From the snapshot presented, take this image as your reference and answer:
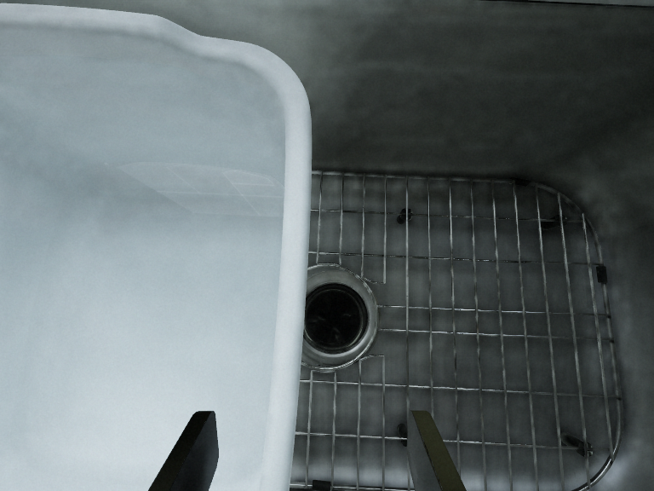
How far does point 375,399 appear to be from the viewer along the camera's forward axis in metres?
0.343

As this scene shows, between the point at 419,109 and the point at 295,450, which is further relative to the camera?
the point at 295,450

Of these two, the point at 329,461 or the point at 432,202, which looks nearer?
the point at 329,461

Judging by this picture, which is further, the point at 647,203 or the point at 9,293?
the point at 647,203

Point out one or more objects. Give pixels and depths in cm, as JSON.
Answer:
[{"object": "sink bottom grid", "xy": [559, 219], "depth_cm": 35.3}]

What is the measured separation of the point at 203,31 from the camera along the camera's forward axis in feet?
0.654

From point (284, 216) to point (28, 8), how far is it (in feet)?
0.642

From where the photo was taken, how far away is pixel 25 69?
0.671ft

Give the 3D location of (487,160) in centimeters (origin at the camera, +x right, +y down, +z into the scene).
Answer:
(18.9, -10.0, 33.9)

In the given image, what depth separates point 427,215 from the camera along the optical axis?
0.355m

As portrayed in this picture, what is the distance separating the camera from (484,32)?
0.192 metres

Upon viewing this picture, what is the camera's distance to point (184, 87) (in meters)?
0.211

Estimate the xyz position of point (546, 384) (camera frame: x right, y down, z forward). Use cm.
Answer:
(26.4, 16.7, 34.7)

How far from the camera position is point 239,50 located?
0.597ft

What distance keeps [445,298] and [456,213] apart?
0.372 feet

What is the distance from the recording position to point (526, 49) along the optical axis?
0.664ft

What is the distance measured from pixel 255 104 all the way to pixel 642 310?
17.79 inches

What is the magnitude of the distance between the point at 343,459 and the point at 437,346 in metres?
0.170
